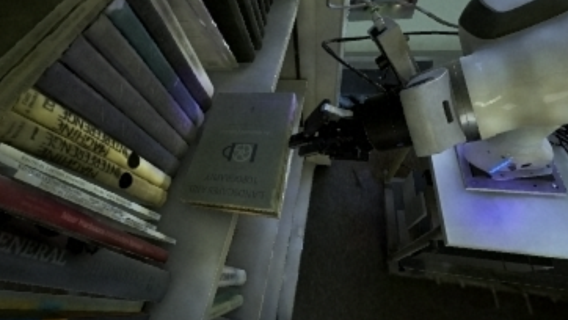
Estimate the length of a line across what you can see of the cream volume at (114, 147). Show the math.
True span ≈ 23.7 cm
Opposite edges: (18, 97), (170, 177)
Span in pixels = √((170 - 18)² + (177 - 97)²) = 172 px
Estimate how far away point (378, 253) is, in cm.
140.1
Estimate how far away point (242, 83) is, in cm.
56.9
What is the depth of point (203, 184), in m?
0.401
